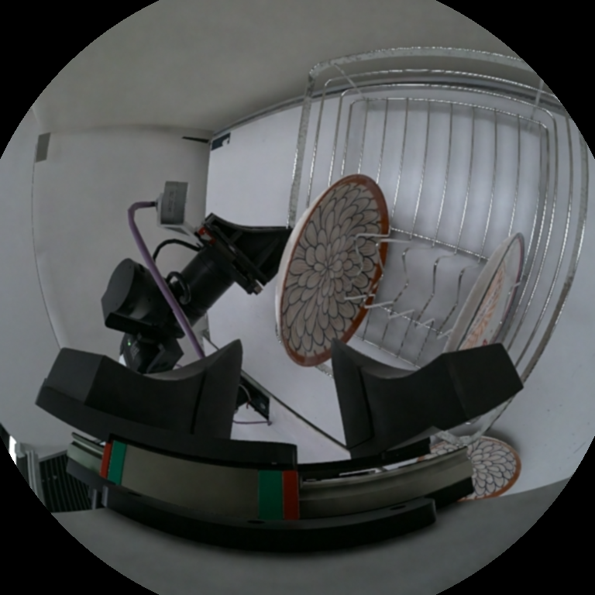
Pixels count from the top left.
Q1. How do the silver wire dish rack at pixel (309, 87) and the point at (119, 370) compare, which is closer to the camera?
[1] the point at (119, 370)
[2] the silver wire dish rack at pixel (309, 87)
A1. [1]

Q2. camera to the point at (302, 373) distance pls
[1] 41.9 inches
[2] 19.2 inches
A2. [2]

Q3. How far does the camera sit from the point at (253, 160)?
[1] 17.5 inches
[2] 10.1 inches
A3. [1]

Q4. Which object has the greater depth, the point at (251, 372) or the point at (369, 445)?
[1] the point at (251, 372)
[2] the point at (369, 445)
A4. [1]

